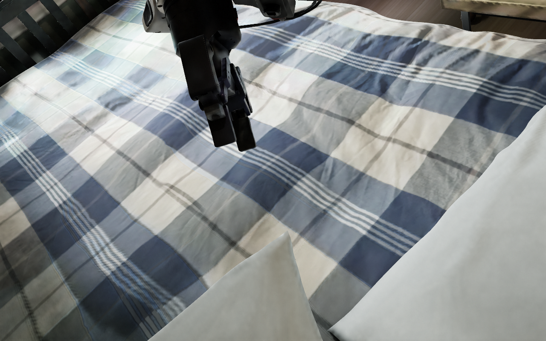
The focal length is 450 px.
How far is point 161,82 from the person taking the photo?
3.906ft

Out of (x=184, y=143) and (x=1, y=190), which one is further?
(x=1, y=190)

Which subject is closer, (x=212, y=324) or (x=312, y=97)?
(x=212, y=324)

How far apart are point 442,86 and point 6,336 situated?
34.15 inches

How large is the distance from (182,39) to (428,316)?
1.262 feet

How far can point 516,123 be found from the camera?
673 millimetres

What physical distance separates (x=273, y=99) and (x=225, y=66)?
20.40 inches

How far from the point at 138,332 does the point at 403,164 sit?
47.5cm

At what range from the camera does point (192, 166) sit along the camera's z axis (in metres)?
0.913

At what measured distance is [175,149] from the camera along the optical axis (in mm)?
957

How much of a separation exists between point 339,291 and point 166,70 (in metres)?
0.839

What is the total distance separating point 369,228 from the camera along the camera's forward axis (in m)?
0.662

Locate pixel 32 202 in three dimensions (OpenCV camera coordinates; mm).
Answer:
(-549, 73, 1020)

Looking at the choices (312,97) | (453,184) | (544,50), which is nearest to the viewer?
(453,184)

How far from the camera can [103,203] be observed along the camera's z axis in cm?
93.4

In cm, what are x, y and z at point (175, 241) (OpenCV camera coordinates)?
(-16.6, 12.1, 76.2)

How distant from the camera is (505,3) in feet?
2.727

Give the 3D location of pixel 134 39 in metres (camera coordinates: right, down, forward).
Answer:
(-0.443, -0.420, 1.426)

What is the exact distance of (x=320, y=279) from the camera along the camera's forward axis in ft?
2.052

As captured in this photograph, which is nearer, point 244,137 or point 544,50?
point 244,137

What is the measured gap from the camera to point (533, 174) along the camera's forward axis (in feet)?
1.616

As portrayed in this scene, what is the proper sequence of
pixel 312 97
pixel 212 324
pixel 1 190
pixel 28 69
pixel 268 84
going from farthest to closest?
pixel 28 69 > pixel 1 190 > pixel 268 84 > pixel 312 97 > pixel 212 324

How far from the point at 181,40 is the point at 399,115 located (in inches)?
18.28
